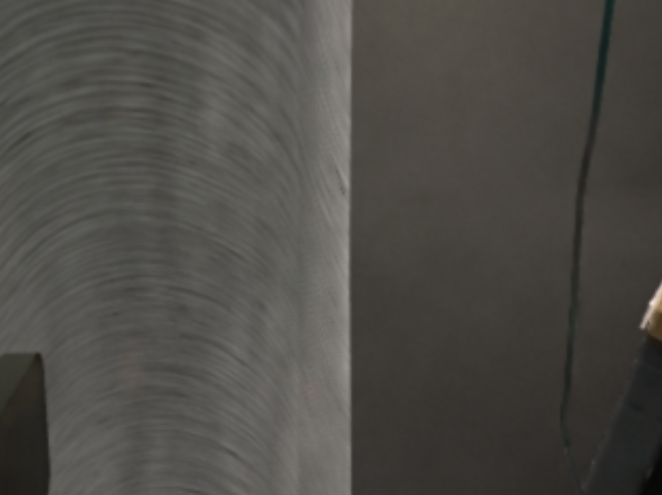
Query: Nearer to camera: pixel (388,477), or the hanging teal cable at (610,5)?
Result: The hanging teal cable at (610,5).
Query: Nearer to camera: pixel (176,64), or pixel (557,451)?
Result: Pixel (176,64).
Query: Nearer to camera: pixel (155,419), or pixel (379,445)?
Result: Pixel (155,419).
